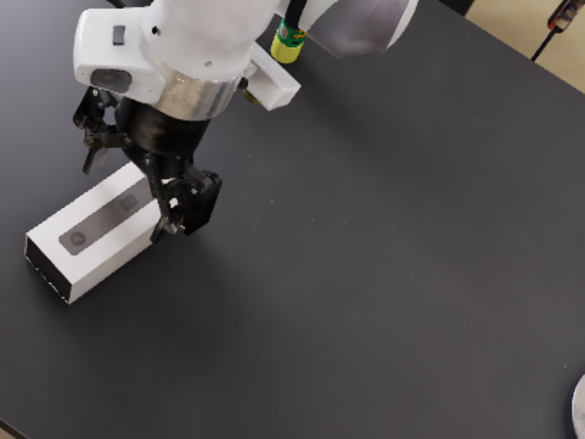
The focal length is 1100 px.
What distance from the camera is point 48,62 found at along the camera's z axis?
44.10 inches

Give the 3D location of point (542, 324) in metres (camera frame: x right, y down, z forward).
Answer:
(0.253, 0.107, 1.121)

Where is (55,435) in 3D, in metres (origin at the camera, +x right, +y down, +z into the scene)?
(-0.206, 0.187, 0.941)

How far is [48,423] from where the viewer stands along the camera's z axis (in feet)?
3.10

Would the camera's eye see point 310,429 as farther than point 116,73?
Yes

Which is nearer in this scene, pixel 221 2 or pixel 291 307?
pixel 221 2

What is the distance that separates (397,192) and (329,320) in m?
0.17

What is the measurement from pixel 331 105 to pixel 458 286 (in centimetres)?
23.7

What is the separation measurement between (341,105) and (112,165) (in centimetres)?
26.3

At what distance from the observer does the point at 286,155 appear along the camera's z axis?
114.0 centimetres

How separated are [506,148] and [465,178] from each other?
0.07 metres

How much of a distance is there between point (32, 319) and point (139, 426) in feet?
0.46

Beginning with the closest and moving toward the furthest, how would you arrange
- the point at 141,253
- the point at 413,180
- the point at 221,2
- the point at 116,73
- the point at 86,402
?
the point at 221,2, the point at 116,73, the point at 86,402, the point at 141,253, the point at 413,180

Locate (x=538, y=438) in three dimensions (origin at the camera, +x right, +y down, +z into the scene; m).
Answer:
(0.236, 0.210, 1.059)

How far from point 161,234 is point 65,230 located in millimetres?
87

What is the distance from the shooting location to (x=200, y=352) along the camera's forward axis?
3.322 feet

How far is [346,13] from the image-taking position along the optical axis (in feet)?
2.72

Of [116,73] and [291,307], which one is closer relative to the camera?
[116,73]

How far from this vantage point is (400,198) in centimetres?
115.0

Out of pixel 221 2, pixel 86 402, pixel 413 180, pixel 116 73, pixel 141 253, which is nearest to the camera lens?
pixel 221 2

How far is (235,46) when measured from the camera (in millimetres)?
806

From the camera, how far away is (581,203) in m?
1.21

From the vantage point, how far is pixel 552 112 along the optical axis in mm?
1258
